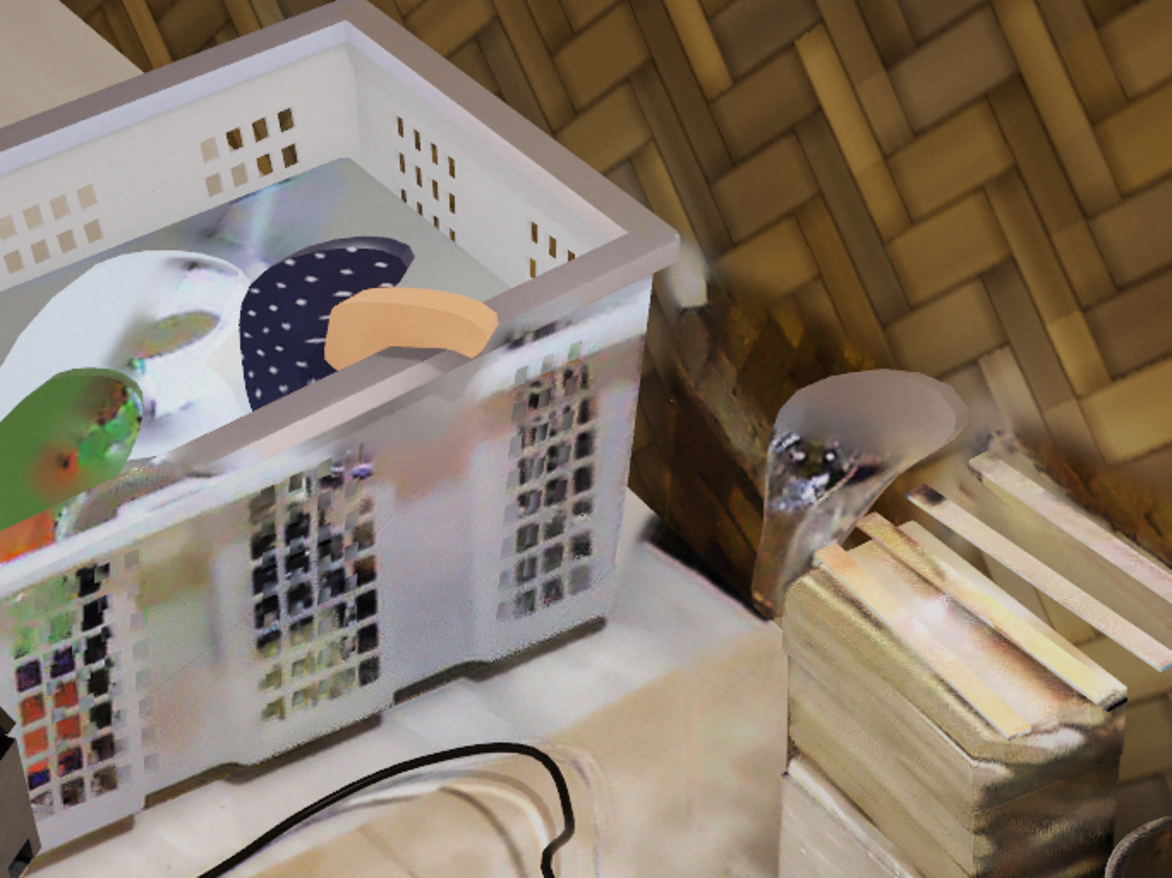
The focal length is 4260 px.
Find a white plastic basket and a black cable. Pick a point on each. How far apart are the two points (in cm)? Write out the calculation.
White plastic basket: pixel (350, 445), depth ~ 174.2 cm
Black cable: pixel (546, 762), depth ~ 177.1 cm
Gap in the image plane ~ 15.5 cm
Depth gap = 177.1 - 174.2 = 2.9 cm
Straight-line distance = sqrt(gap in the image plane**2 + depth gap**2) = sqrt(15.5**2 + 2.9**2) = 15.8 cm
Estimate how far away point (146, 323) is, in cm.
183.0
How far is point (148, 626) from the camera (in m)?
1.731
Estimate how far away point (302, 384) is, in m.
1.780
